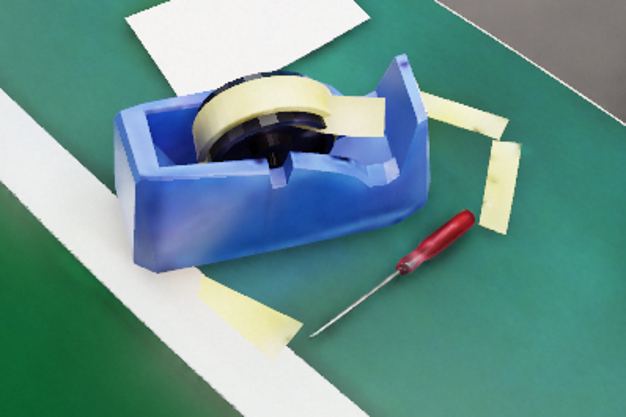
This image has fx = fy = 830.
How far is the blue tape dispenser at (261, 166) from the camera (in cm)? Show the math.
Physical size ≈ 18.0 cm
Edge pixels: (118, 195), (427, 133)
Size in the image = √((427 − 118)² + (195 − 133)²) = 315 px
Distance from the camera = focal length × physical size / size in the image = 830 × 18.0 / 315 = 47.4 cm
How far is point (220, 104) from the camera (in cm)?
44.3
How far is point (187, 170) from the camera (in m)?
0.437
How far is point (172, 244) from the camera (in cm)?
47.6
